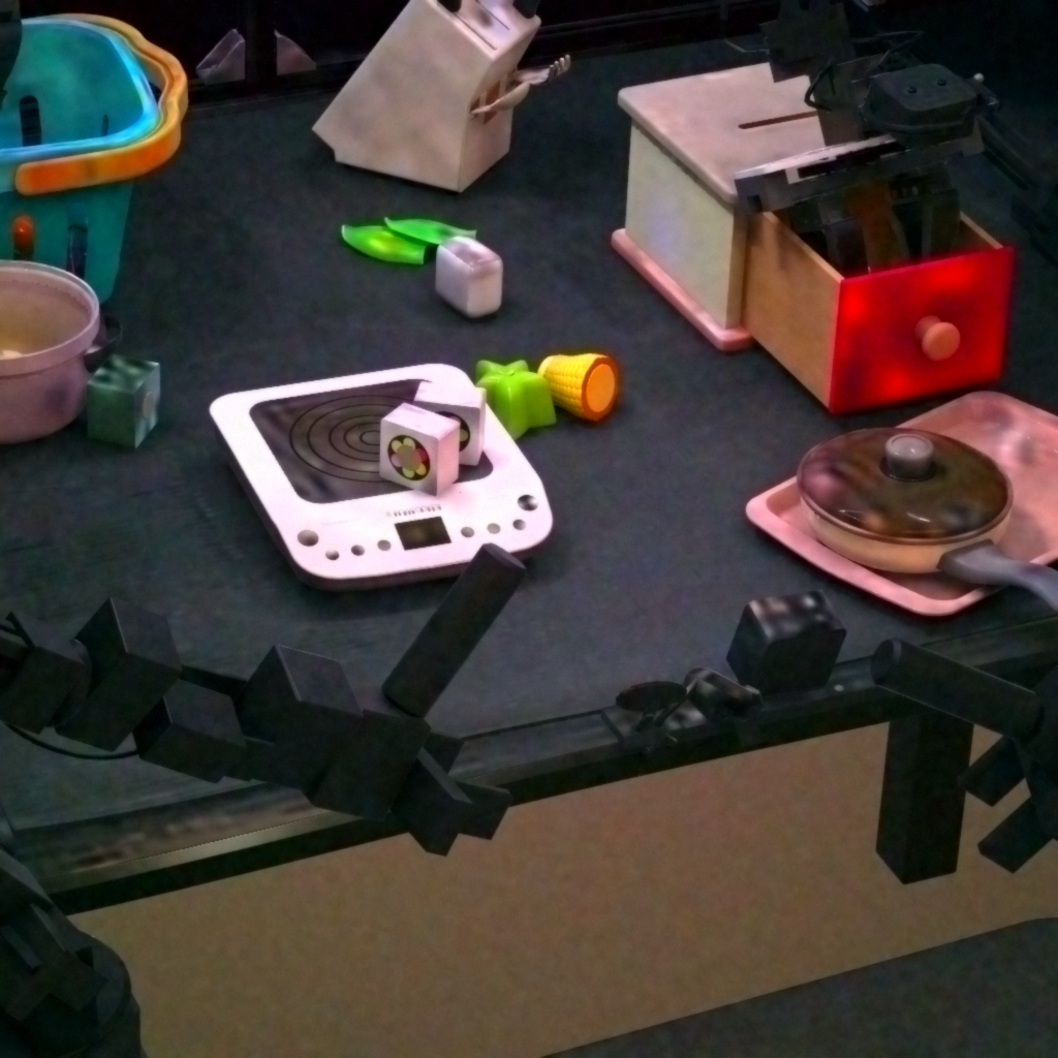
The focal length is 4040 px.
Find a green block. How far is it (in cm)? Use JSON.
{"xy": [116, 390], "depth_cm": 228.0}
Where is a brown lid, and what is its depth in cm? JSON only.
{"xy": [861, 497], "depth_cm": 220.1}
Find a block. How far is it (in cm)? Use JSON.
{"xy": [430, 442], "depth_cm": 218.4}
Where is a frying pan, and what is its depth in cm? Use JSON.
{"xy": [990, 569], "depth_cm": 216.8}
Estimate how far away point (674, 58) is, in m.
2.764
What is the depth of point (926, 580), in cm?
221.0
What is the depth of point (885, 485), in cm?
220.8
